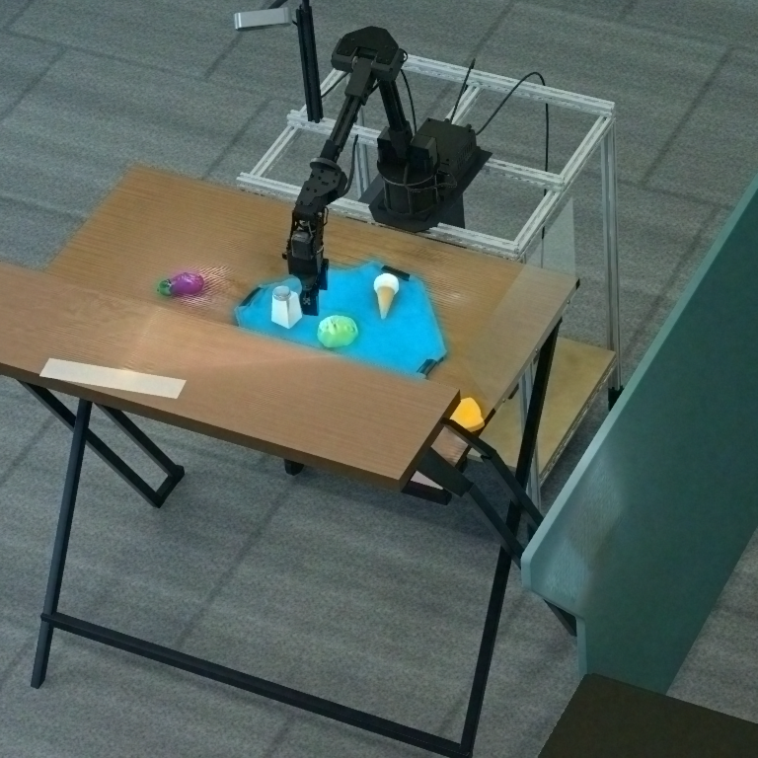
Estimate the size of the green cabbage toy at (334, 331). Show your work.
Physical size ≈ 6.2 cm
Opposite edges: (317, 331), (358, 331)
Size in the image = 358 - 317 = 41 px
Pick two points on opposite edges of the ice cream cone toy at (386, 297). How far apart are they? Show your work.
Physical size ≈ 6.7 cm
Opposite edges: (386, 273), (386, 315)
Size in the image = 315 - 273 = 42 px
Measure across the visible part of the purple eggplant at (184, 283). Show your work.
Physical size ≈ 7.1 cm
Opposite edges: (159, 285), (204, 282)
Size in the image = √((204 - 159)² + (285 - 282)²) = 45 px
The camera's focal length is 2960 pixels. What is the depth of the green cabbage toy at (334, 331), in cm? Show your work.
Depth = focal length · physical size / size in the image = 2960 · 6.2 / 41 = 447.6 cm
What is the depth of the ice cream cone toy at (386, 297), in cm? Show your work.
Depth = focal length · physical size / size in the image = 2960 · 6.7 / 42 = 472.2 cm
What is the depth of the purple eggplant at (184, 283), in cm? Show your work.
Depth = focal length · physical size / size in the image = 2960 · 7.1 / 45 = 467.0 cm
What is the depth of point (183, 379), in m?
4.305
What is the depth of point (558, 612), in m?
4.890
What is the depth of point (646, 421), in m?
4.370
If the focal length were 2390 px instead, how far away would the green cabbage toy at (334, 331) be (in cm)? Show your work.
Depth = focal length · physical size / size in the image = 2390 · 6.2 / 41 = 361.4 cm
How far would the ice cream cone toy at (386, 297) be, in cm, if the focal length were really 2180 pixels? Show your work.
Depth = focal length · physical size / size in the image = 2180 · 6.7 / 42 = 347.8 cm
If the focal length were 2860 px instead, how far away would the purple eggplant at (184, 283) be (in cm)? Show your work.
Depth = focal length · physical size / size in the image = 2860 · 7.1 / 45 = 451.2 cm
